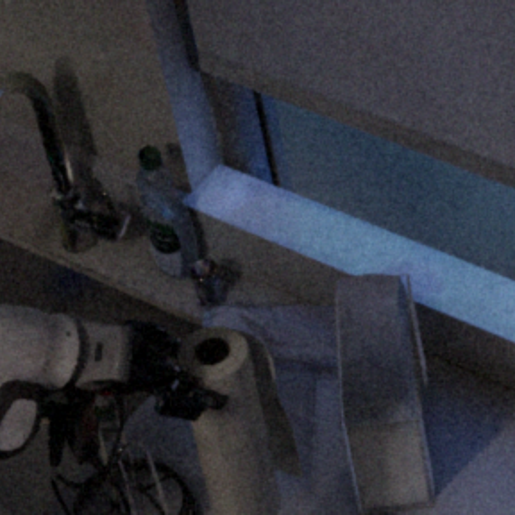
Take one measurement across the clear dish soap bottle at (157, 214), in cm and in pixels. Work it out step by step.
Actual span ~ 6.4 cm
Edges: (143, 218), (185, 207)
Span in the image = sqrt((185 - 143)**2 + (218 - 207)**2) = 43 px
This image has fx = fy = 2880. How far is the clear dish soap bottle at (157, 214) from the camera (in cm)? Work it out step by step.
Depth = focal length * actual span / span in the image = 2880 * 6.4 / 43 = 428.7 cm
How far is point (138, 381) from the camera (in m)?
3.315
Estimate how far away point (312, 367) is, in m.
3.965
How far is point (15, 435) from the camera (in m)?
3.253
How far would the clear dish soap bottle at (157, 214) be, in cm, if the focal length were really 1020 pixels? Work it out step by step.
Depth = focal length * actual span / span in the image = 1020 * 6.4 / 43 = 151.8 cm
